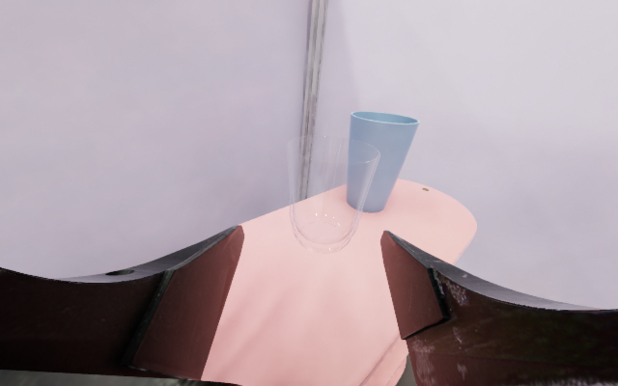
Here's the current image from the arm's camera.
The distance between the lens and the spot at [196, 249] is 10 cm.
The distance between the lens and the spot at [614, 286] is 51 cm.
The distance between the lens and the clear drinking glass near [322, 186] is 18 cm.
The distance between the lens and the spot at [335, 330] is 16 cm.
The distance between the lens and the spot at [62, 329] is 4 cm.
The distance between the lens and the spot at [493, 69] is 47 cm.
